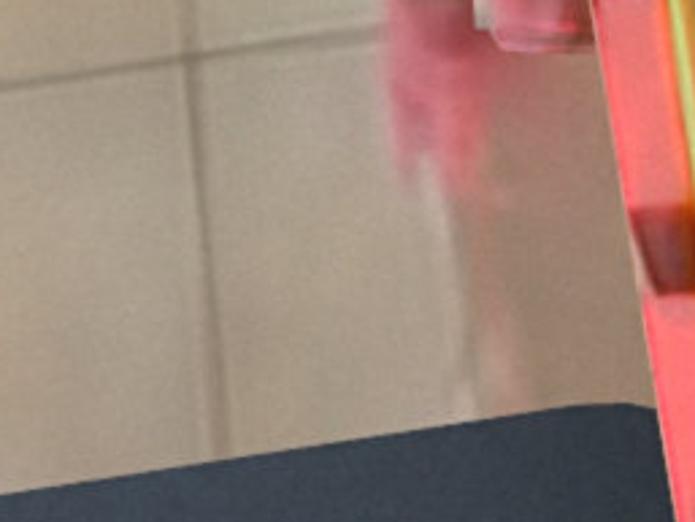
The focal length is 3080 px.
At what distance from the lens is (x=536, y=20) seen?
3.233 ft

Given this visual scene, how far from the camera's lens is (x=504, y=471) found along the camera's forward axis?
1162 millimetres

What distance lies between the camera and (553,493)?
45.52 inches

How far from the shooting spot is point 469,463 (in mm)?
1166
